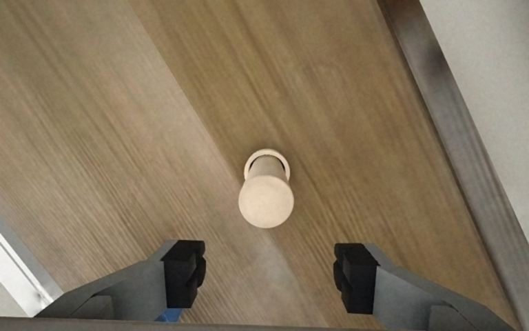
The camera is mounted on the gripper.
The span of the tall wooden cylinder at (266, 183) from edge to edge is 0.028m.
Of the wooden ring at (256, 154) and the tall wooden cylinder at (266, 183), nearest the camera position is the tall wooden cylinder.
